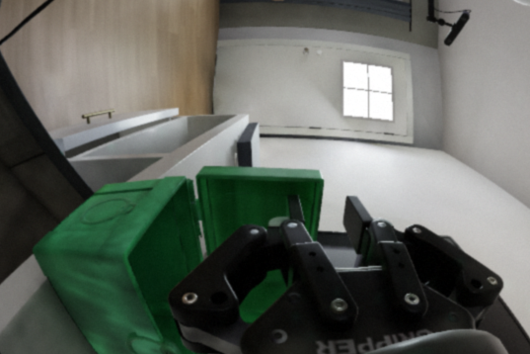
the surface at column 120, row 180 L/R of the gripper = left
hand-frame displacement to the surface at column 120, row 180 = 24 cm left, 3 cm down, 15 cm forward
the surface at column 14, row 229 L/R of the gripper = left
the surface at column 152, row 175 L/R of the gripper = left
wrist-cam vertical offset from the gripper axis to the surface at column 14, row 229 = 4 cm down
